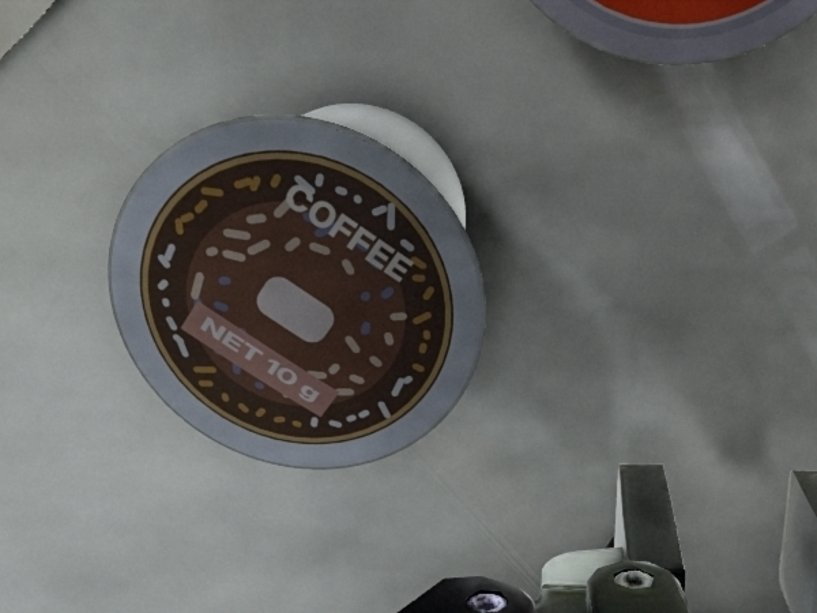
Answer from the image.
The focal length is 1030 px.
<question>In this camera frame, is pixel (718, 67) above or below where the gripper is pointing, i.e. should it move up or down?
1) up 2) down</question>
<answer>1</answer>
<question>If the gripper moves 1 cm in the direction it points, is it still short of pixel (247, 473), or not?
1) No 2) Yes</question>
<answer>2</answer>
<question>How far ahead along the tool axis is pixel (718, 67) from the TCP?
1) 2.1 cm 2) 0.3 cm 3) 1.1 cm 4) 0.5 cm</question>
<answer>1</answer>
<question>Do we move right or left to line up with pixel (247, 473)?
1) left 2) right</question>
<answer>1</answer>
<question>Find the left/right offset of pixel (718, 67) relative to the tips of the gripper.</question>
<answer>Left: 0.2 cm.</answer>
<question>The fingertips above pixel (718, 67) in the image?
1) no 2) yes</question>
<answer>1</answer>
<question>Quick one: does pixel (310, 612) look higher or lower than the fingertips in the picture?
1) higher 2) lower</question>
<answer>2</answer>
